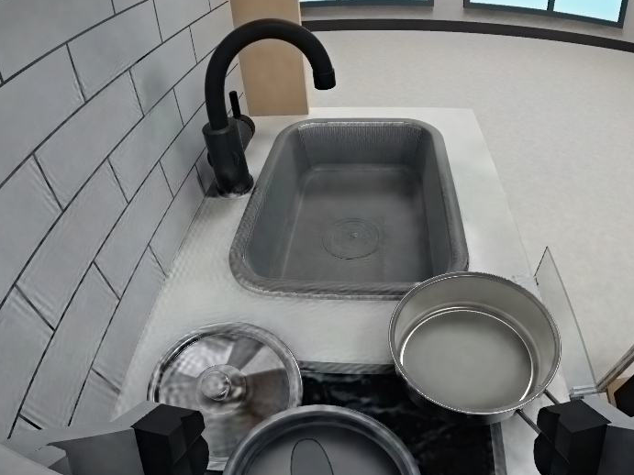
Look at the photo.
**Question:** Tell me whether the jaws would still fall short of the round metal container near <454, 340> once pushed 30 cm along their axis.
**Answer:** No.

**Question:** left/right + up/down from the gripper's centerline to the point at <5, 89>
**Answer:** 16.2 cm to the left; 10.7 cm up.

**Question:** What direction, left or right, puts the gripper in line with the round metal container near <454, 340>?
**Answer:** Right.

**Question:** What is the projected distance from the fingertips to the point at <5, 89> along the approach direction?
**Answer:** 2.7 cm.

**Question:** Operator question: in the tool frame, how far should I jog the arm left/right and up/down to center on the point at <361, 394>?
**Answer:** 0.6 cm to the left; 4.2 cm down.

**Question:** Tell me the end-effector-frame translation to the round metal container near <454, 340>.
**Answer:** 5.0 cm to the right; 1.7 cm down; 15.1 cm forward.

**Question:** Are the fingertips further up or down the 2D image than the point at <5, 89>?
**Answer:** Down.

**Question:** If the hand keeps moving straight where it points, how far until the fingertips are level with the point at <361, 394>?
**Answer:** 12.8 cm.

